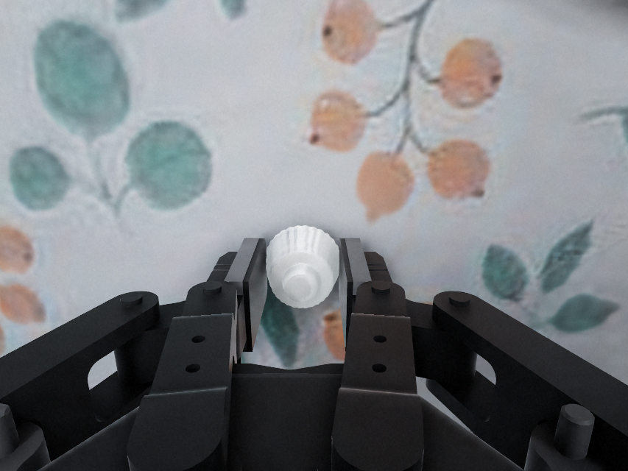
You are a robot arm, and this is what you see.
Camera distance of pixel column 474, row 15 in centimeters?
Answer: ~14.6 cm
What is the Euclidean distance between pixel column 412, row 374 and pixel column 474, row 15 in centimeters?
Answer: ~12.1 cm
what is distance of pixel column 439, row 459 to the camera
Measure in centimeters.
Answer: ~6.8 cm
Pick the farther one: pixel column 601, row 413 or pixel column 364, row 249.
Answer: pixel column 364, row 249
Give an estimate of the distance between pixel column 439, row 459 and pixel column 4, row 398. Measure in centimeters.
Answer: ~7.2 cm
